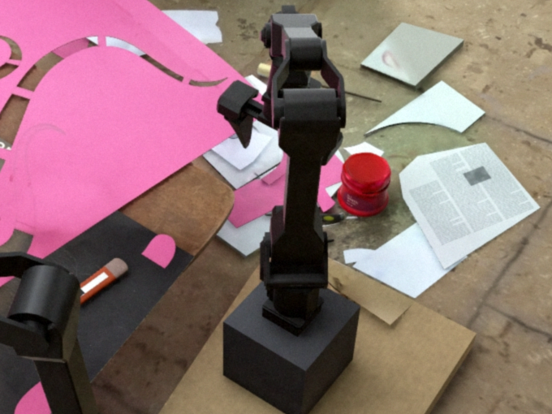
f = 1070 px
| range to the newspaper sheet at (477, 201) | 1.92m |
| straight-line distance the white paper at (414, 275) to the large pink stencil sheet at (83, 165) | 0.58m |
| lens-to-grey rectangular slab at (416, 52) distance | 2.19m |
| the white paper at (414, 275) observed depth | 1.79m |
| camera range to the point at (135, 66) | 1.76m |
